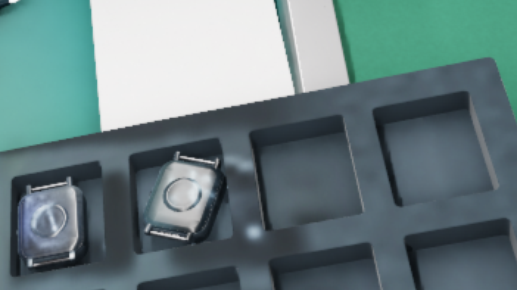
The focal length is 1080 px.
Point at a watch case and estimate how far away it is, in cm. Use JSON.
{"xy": [186, 197], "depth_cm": 59.6}
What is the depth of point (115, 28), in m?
0.72
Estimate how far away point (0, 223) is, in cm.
60.7
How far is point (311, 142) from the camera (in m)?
0.62
